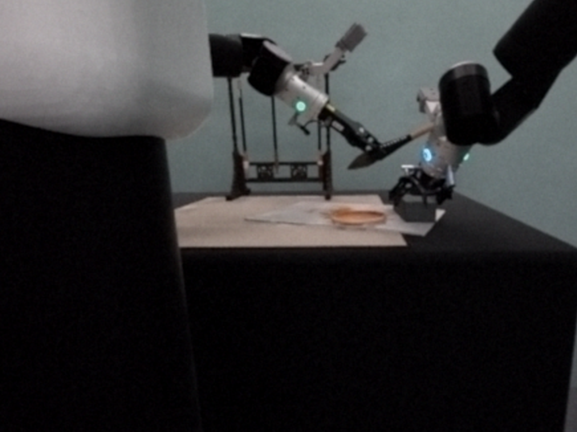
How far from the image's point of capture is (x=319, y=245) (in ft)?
1.62

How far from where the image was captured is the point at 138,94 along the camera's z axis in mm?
208

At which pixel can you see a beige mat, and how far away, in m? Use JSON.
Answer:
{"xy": [206, 220], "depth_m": 0.720}

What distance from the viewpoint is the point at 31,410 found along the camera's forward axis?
23.2 cm

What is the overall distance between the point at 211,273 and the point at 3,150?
1.037ft

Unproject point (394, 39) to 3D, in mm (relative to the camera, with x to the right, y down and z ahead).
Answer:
(335, -533, 1021)

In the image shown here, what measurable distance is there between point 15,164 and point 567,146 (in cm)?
128.6

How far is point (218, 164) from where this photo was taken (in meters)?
1.22

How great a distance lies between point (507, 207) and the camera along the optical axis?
1.04m

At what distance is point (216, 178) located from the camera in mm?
1225

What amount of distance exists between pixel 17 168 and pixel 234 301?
1.090ft

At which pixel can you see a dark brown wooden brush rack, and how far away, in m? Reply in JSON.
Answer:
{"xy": [239, 175], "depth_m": 1.000}

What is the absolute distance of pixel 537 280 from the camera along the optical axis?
411 mm

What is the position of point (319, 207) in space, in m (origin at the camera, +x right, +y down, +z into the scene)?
(0.083, -0.019, 0.793)

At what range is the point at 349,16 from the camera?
103.7cm

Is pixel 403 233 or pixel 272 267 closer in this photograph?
pixel 272 267

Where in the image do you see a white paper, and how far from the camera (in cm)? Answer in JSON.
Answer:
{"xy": [303, 212], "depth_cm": 74.3}

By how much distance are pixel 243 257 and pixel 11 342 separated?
281 mm
